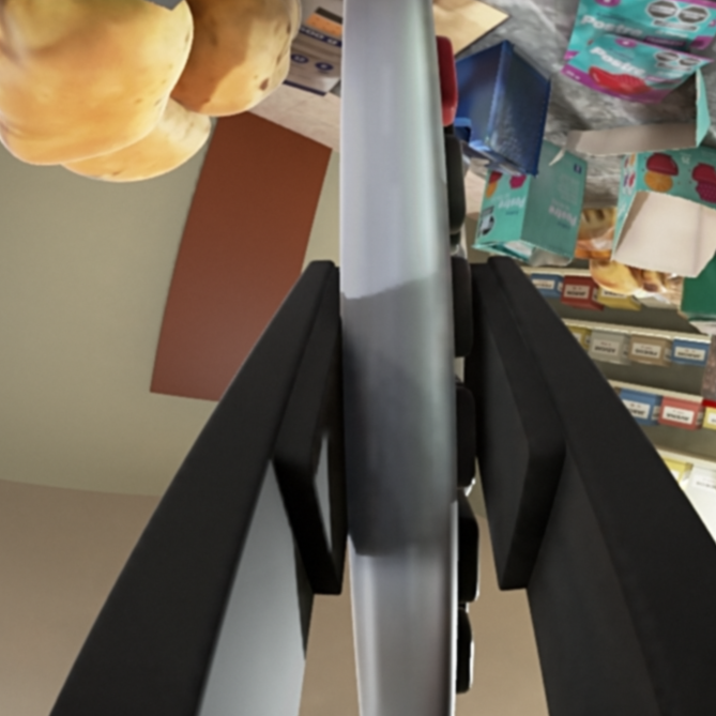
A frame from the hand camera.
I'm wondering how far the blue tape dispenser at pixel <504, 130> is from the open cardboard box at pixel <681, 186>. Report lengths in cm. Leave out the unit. 20.8
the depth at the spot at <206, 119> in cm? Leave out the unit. 36.9
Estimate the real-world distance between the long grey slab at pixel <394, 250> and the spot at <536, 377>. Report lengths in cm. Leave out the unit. 2.1
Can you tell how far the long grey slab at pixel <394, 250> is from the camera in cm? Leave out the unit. 5.1
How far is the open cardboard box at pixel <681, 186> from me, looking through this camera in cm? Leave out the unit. 36.5
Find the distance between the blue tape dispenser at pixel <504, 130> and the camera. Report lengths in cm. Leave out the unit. 32.1
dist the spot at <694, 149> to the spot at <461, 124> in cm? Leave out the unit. 25.4
